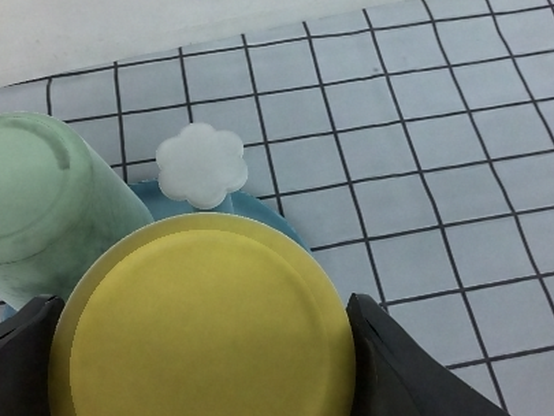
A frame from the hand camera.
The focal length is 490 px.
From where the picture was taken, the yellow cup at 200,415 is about 0.085 m away.
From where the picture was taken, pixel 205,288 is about 0.093 m away.
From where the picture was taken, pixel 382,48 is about 0.355 m away.
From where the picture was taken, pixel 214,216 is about 0.099 m away.
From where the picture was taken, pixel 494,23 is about 0.369 m away.
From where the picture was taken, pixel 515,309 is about 0.288 m away.
